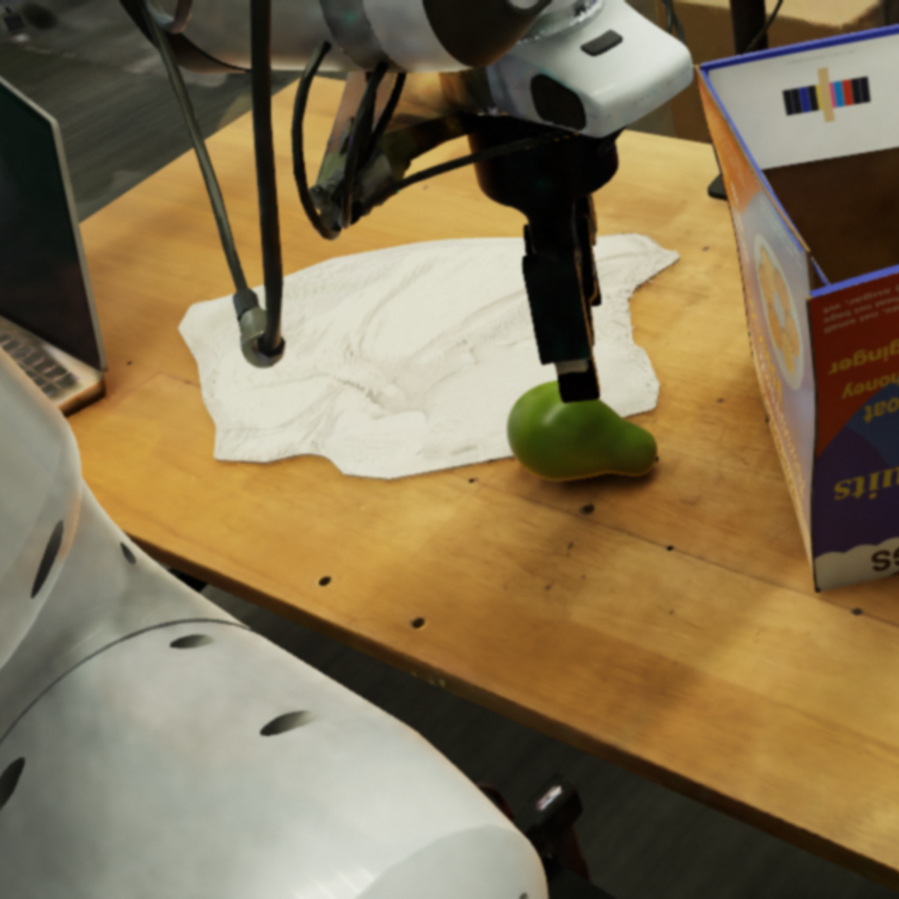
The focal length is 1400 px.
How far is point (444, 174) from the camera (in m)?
1.288
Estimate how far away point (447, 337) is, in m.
1.071
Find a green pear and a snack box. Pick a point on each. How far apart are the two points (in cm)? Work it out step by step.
Green pear: pixel (558, 447), depth: about 89.3 cm
Snack box: pixel (898, 239), depth: about 95.5 cm
Difference across the image: about 26.9 cm
Depth difference = 95.5 - 89.3 = 6.2 cm
Straight-line distance = sqrt(difference across the image^2 + depth difference^2) = sqrt(26.9^2 + 6.2^2) = 27.6 cm
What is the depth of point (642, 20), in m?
0.662
